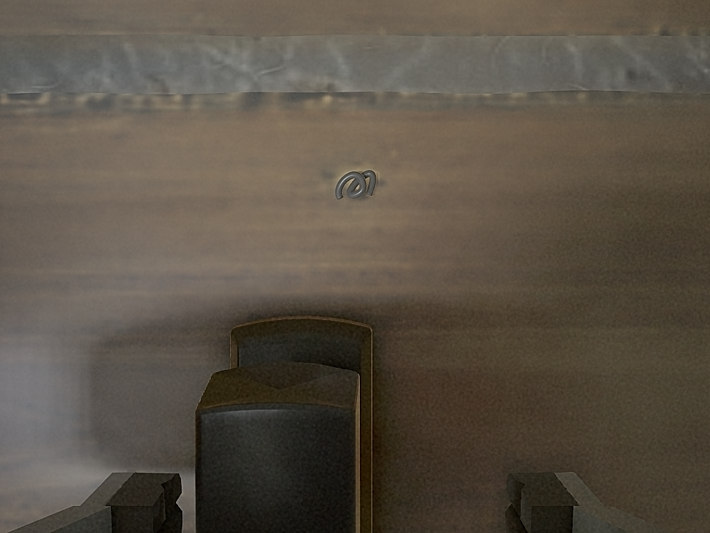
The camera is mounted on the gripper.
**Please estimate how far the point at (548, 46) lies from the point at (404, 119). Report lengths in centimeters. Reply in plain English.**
Straight line: 4.6 cm.

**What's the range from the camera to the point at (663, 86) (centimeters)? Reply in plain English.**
15.3 cm or so.

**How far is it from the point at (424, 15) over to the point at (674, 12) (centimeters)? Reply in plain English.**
7.1 cm

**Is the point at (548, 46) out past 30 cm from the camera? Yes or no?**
No.

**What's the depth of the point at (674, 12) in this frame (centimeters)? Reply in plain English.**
15.3 cm from the camera.

